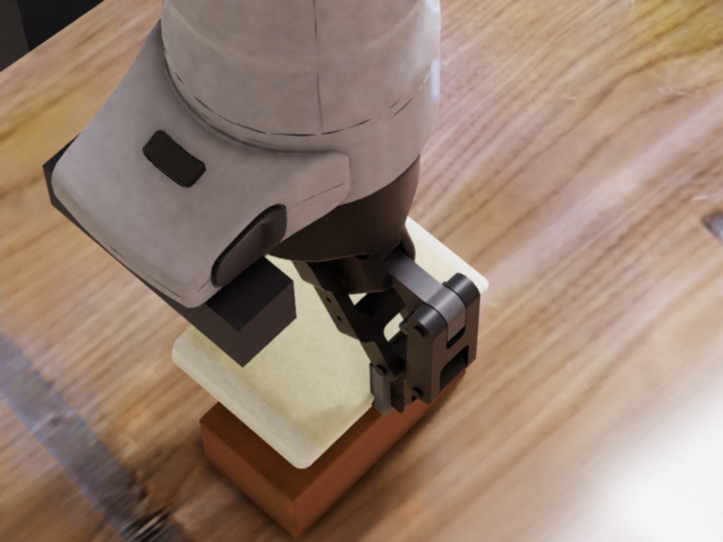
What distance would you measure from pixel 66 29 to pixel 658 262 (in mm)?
281

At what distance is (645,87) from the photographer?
46.37 inches

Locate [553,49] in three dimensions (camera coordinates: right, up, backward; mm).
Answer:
(84, 97, -1188)

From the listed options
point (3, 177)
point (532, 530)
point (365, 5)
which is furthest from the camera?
point (3, 177)

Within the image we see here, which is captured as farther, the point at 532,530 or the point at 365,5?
the point at 532,530

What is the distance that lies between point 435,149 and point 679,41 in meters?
0.119

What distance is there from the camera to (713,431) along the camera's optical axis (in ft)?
3.608

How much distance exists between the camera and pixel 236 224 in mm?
842

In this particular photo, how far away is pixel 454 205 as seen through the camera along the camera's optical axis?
3.781 ft

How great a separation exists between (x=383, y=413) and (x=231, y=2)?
278 mm

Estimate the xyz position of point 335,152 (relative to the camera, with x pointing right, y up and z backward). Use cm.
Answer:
(-0.8, 3.7, -84.6)

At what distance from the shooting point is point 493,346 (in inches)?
44.10

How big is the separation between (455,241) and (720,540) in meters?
0.171

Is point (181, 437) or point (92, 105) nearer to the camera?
point (181, 437)

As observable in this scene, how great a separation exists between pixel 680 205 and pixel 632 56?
0.252ft

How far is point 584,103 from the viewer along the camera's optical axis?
1.175 meters

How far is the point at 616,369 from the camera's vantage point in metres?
1.114

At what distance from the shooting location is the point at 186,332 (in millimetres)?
1030

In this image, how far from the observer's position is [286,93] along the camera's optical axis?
32.38 inches

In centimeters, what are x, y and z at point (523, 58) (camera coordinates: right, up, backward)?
(7.1, 9.3, -118.6)

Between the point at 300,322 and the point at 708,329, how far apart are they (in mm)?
190

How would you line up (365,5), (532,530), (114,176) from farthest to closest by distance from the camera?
(532,530), (114,176), (365,5)
